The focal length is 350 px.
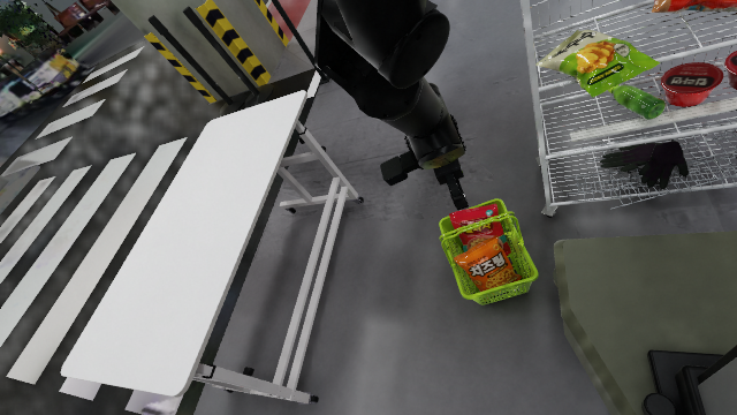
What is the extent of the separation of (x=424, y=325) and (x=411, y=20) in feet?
4.111

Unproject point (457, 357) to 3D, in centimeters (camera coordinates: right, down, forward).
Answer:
(31.8, 53.6, 124.8)

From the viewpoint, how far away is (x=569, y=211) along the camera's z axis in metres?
1.366

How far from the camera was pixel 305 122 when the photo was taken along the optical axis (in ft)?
8.537

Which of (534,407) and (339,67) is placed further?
(534,407)

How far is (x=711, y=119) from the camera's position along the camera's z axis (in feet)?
4.350

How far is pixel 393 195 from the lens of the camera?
1.816m

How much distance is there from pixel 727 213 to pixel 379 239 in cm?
125.2

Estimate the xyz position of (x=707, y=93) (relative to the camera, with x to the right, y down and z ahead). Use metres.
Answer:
(0.936, -0.313, 0.967)

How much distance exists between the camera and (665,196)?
49.05 inches

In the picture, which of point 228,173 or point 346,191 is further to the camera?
point 346,191

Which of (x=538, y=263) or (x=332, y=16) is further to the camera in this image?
(x=538, y=263)

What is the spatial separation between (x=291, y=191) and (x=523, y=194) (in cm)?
134.9

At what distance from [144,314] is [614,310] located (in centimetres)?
136.2

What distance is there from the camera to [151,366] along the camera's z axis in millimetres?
977

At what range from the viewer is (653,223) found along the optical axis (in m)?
1.215

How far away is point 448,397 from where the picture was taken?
1192 millimetres
